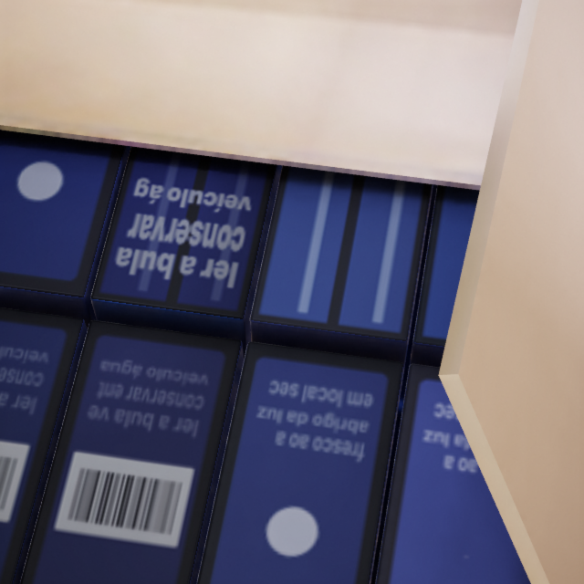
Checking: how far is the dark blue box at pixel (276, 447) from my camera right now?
37.9 cm
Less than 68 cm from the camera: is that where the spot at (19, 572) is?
yep
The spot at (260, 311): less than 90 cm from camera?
yep
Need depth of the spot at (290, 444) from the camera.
37.9 cm
